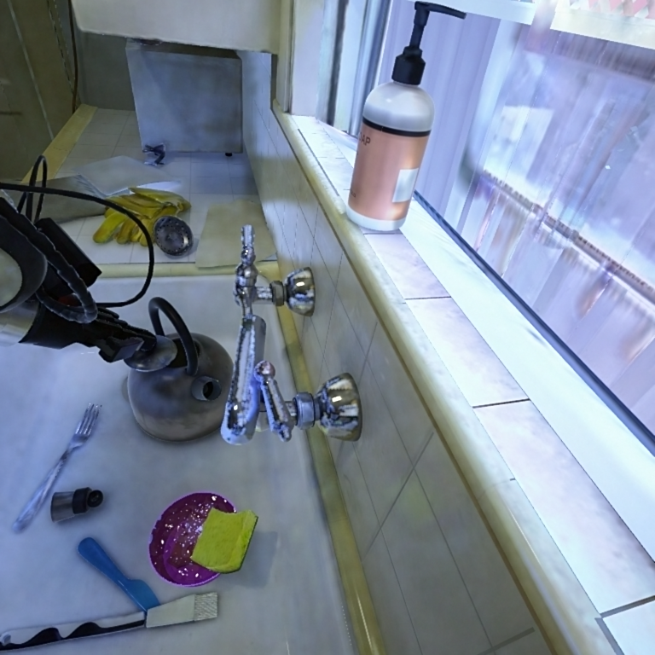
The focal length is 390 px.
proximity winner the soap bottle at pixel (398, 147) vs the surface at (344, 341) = soap bottle at pixel (398, 147)
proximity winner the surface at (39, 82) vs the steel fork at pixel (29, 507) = steel fork at pixel (29, 507)
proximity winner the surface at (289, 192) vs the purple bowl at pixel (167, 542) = purple bowl at pixel (167, 542)
